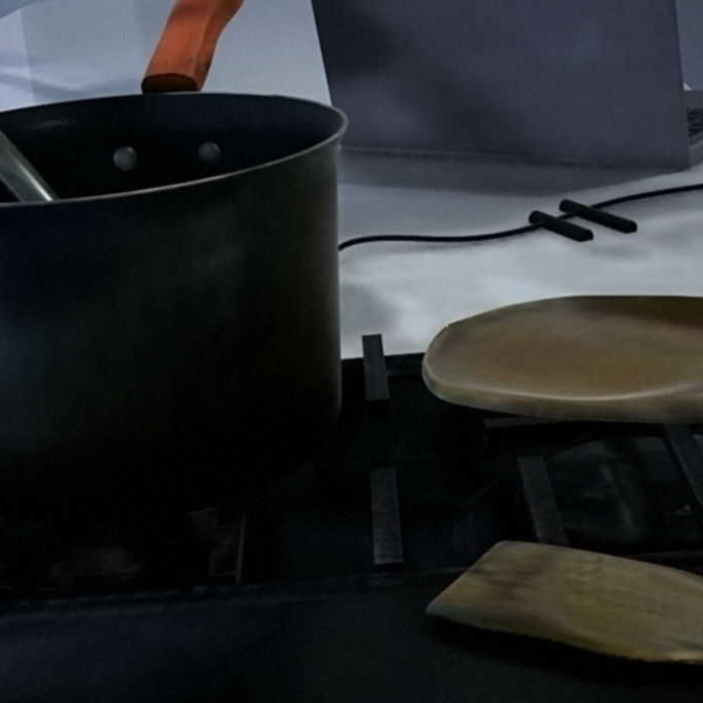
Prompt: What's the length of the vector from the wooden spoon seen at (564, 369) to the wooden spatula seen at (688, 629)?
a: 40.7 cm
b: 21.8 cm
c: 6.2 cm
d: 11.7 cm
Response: b

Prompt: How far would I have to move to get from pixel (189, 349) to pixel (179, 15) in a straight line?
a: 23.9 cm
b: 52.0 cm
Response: a

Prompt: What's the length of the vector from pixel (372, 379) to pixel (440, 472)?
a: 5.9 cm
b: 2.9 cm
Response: a

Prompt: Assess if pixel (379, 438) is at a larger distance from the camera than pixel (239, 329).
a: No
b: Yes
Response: b

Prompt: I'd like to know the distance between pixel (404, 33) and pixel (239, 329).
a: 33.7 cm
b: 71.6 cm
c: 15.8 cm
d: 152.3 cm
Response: b

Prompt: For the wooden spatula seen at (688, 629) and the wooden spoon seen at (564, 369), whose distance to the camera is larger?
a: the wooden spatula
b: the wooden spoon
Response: a

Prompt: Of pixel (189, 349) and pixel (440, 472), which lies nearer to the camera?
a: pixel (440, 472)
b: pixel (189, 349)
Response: b

